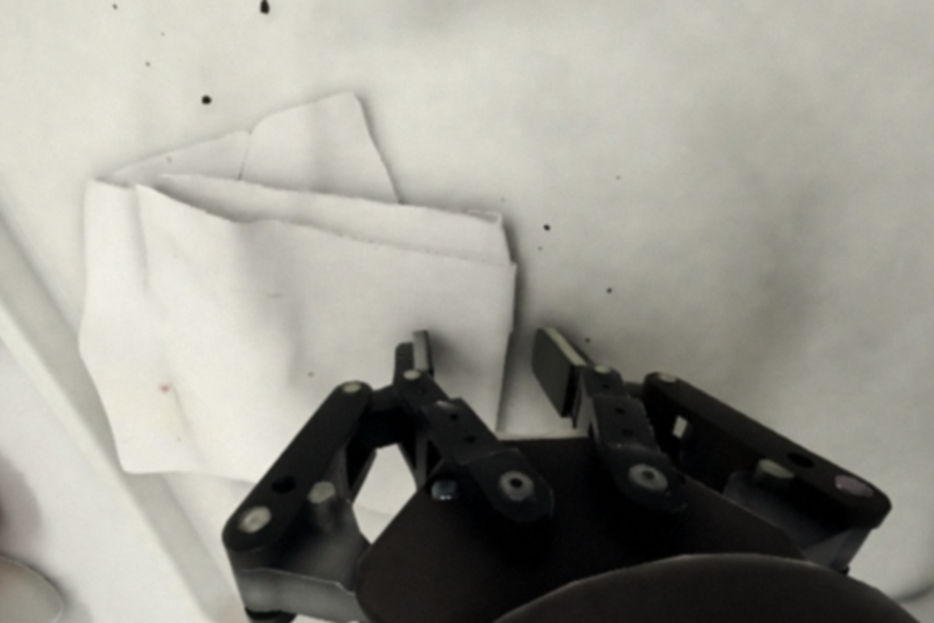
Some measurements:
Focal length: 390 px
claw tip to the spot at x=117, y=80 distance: 182 mm
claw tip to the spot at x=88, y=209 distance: 177 mm
